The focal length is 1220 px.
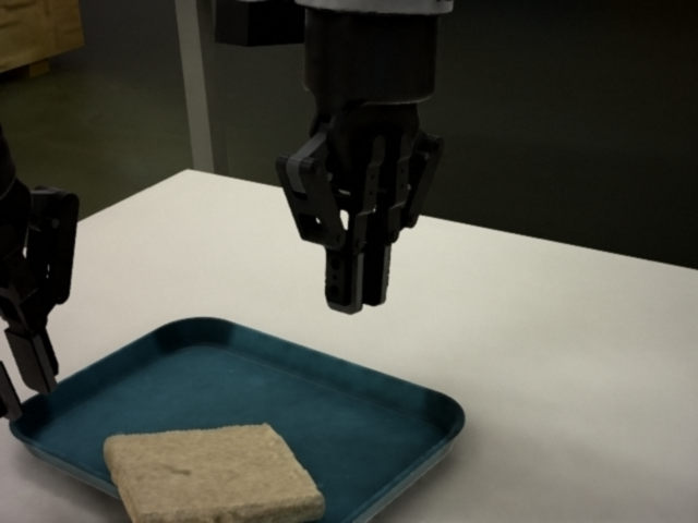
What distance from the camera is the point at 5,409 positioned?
63.1 cm

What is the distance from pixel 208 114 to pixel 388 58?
1.752m

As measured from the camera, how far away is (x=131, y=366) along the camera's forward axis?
0.772 m

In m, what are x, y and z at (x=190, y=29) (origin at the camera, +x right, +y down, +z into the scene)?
(-0.301, -0.439, 2.303)

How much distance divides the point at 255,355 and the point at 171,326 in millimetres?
62

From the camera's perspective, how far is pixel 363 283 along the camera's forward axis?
0.706 metres

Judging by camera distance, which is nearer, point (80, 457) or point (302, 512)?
point (302, 512)

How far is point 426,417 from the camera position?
2.309 feet

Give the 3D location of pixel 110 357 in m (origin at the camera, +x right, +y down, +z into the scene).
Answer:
(-0.149, 0.061, 0.762)

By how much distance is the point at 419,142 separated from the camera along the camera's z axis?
2.402 feet

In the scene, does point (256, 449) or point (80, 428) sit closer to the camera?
point (256, 449)

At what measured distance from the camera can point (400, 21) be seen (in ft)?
2.113

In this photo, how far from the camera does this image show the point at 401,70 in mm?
652

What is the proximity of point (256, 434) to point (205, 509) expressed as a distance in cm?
9.4

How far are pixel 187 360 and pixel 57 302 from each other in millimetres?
164

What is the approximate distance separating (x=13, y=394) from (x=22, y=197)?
0.341ft

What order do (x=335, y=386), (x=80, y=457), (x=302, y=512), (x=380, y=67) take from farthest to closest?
(x=335, y=386) > (x=80, y=457) > (x=380, y=67) > (x=302, y=512)

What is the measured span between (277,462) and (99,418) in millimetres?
142

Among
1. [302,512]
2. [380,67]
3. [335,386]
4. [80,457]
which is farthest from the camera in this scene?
[335,386]

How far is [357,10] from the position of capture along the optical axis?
63.5 cm

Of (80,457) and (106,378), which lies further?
(106,378)

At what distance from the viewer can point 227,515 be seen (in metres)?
0.588

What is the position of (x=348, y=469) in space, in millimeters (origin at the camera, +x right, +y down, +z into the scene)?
(0, 114, 665)
